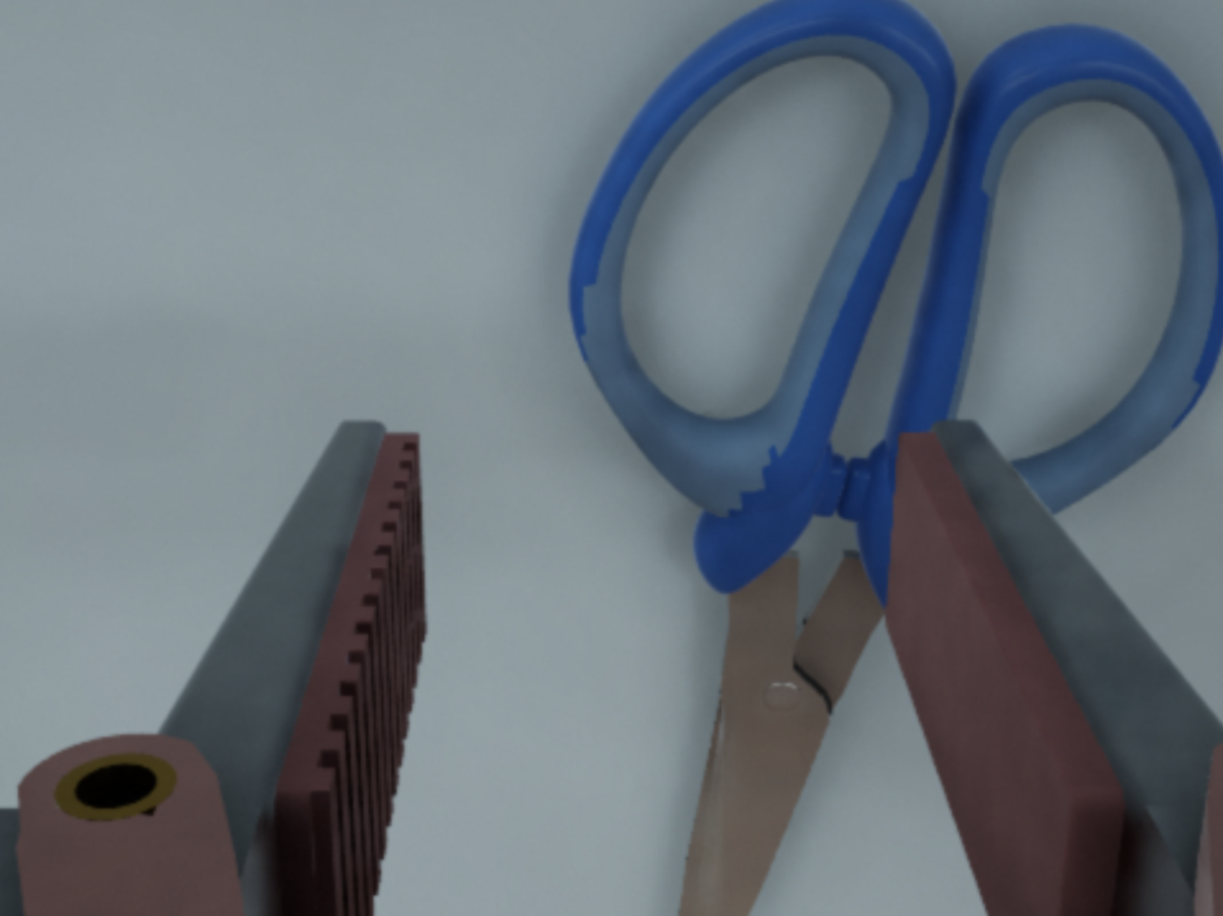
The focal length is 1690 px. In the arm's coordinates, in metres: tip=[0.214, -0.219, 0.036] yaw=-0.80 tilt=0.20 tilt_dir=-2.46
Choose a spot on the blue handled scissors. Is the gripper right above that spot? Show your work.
Blue handled scissors: pixel (799, 674)
Going straight down, the gripper lands at: (650, 277)
Offset right in the image ≈ 0.020 m
Offset up in the image ≈ -0.053 m
Image right, in the arm's axes = (cos(yaw), sin(yaw)) = (cos(-0.80), sin(-0.80)) = (0.697, -0.717)
Image up, in the arm's axes = (-sin(yaw), cos(yaw)) = (0.717, 0.697)
Move = offset right × image right + offset up × image up = 0.020 × (0.697, -0.717) + (-0.053) × (0.717, 0.697) = (-0.024, -0.051) m
New position = tip + move = (0.214, -0.219) + (-0.024, -0.051) = (0.190, -0.270) m
Distance to move = √((-0.024)² + (-0.051)²) = 0.056 m
Lined up (within 0.02 m)? 0.056 ≥ 0.02, so no
